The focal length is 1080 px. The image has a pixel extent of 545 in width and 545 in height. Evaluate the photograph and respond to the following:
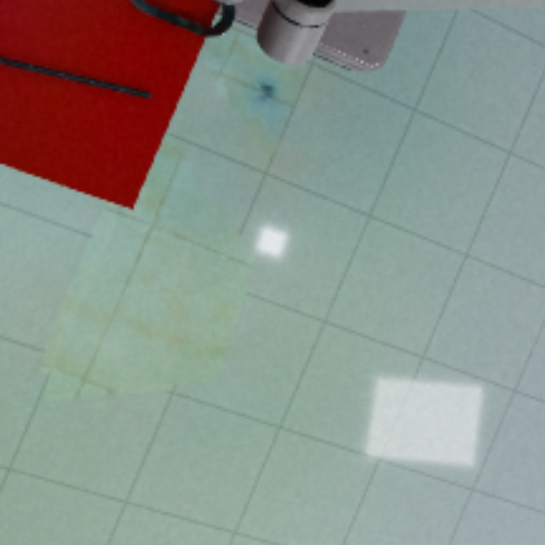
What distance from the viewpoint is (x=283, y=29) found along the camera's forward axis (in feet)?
4.513

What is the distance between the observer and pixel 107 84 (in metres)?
1.819

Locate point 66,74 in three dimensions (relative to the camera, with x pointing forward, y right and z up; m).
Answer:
(1.802, -0.338, 0.329)

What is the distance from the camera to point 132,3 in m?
1.798

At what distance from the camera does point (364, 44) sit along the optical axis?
2.396 m

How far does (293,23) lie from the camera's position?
1.364 m

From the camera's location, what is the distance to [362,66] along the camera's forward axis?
7.912 ft

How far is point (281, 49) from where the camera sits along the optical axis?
140.2cm

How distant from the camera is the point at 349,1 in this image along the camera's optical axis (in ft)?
6.622

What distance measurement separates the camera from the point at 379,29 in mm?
2395
